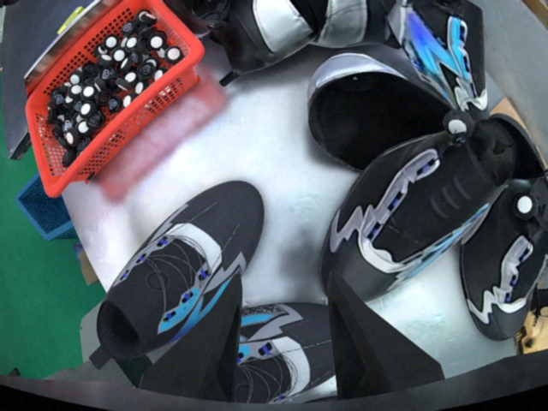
Need depth of the black shoe at (431, 208) from the camera. Answer: Around 22.0 centimetres.
depth from camera for the dial at (145, 71) Answer: Roughly 33.5 centimetres from the viewpoint.
Which would the camera see as farther away: the red plastic basket at (186, 75) or the spot at (471, 80)? Answer: The red plastic basket at (186, 75) sits farther back.
I want to know how far the spot at (233, 229) is from the camera. Answer: Somewhere near 29.7 centimetres.
